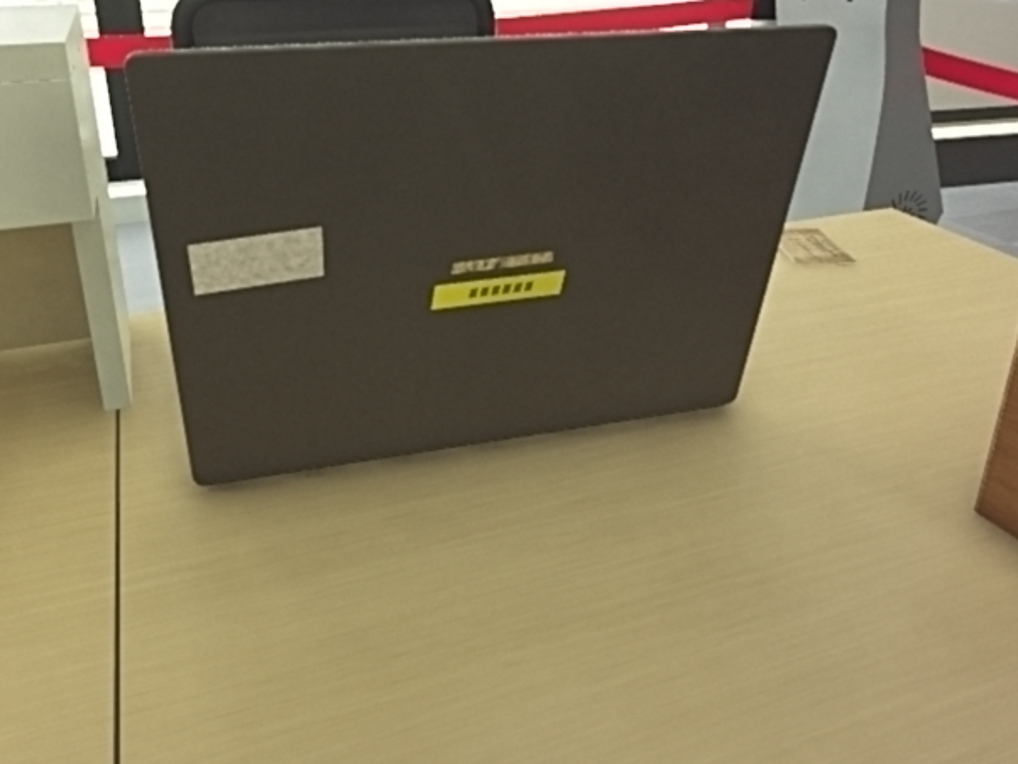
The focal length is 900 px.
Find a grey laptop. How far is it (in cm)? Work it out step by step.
Location: (357, 316)
Edges: (157, 269), (779, 243)
Apparent size = √((779 − 157)² + (269 − 243)²) = 623 px
True size ≈ 32.4 cm
Depth = focal length × true size ÷ apparent size = 900 × 32.4 ÷ 623 = 46.8 cm
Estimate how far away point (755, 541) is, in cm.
44.7
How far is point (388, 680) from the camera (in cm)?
36.8
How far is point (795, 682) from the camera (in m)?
0.37
